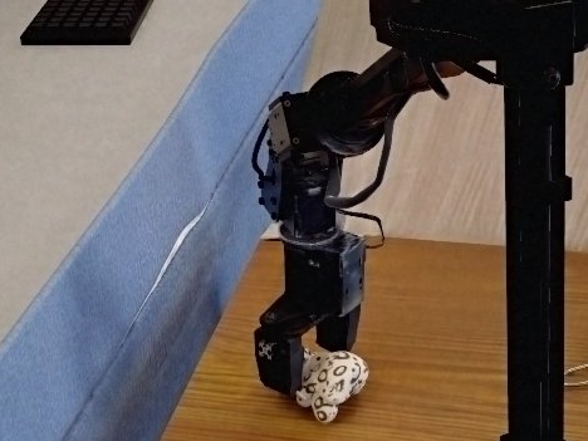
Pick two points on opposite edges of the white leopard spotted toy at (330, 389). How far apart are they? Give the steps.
Physical size ≈ 4.9 cm
Edge pixels: (325, 423), (337, 351)
Size in the image = √((337 - 325)² + (423 - 351)²) = 73 px
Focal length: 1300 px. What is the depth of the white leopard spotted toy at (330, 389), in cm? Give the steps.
Distance from the camera = focal length × physical size / size in the image = 1300 × 4.9 / 73 = 87.3 cm
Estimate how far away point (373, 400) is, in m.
0.913
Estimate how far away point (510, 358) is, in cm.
60.1
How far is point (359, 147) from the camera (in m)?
0.745
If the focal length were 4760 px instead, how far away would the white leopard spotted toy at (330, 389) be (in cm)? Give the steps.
Distance from the camera = focal length × physical size / size in the image = 4760 × 4.9 / 73 = 319.5 cm
